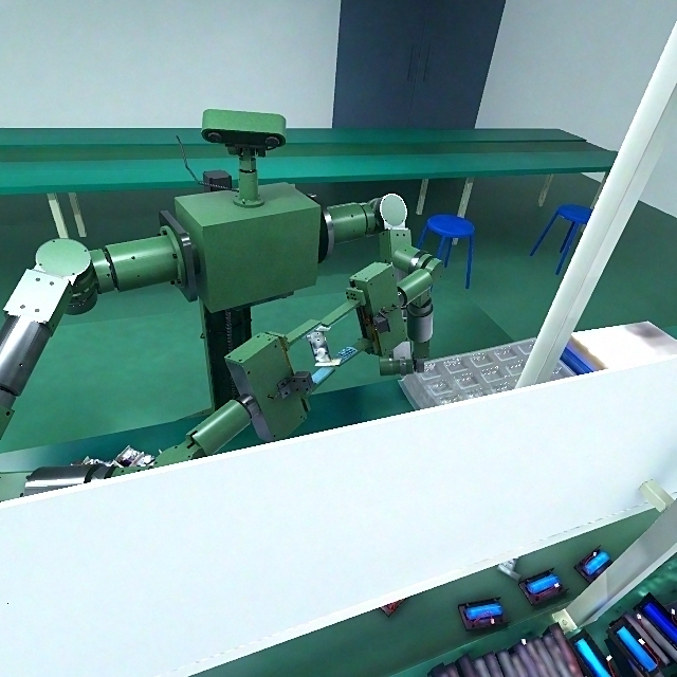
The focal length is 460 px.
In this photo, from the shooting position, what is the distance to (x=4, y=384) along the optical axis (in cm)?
67.8

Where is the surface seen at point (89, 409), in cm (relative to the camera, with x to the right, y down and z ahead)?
(-109.1, 31.3, 201.2)

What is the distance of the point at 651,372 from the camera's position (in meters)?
0.488

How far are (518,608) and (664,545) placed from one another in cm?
33.7

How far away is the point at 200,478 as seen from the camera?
0.343m

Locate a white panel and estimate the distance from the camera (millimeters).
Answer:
(326, 359), 783 millimeters

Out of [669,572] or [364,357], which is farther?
[364,357]

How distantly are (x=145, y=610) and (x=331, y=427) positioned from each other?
2.528ft

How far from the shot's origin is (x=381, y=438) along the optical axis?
1.283 ft

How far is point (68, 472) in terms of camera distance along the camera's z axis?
0.620m

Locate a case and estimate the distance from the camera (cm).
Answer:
(647, 602), 87.8 cm

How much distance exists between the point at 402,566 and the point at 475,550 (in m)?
0.121

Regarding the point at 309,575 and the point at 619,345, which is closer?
the point at 309,575

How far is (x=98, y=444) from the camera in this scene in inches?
42.56

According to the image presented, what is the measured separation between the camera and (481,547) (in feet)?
2.070

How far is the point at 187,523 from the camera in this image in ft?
1.215

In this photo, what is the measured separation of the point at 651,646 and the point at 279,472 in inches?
34.48

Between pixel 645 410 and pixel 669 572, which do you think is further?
pixel 669 572

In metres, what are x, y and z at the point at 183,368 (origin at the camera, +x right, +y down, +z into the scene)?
(-0.766, 0.149, 2.270)
